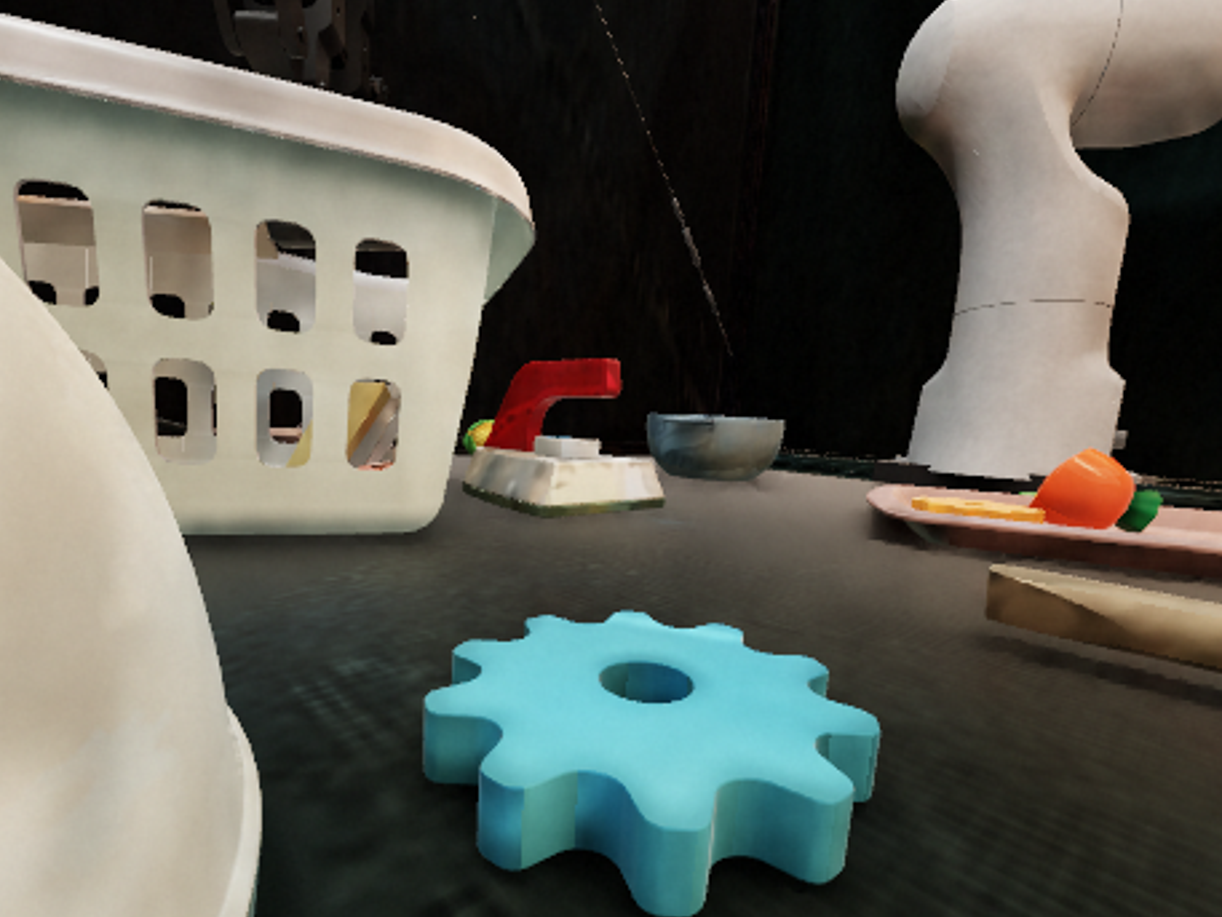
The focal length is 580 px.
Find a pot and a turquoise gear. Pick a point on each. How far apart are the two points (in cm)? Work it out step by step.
Pot: at (760, 445), depth ≈ 45.2 cm
Turquoise gear: at (723, 741), depth ≈ 6.1 cm
Difference in the image plane ≈ 14.3 cm
Depth difference = 45.2 - 6.1 = 39.1 cm
Straight-line distance = sqrt(difference in the image plane^2 + depth difference^2) = sqrt(14.3^2 + 39.1^2) = 41.6 cm
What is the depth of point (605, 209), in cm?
71.2
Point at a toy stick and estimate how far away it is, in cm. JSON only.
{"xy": [1164, 616], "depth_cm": 10.3}
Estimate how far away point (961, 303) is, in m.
0.507
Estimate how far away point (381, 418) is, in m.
0.281
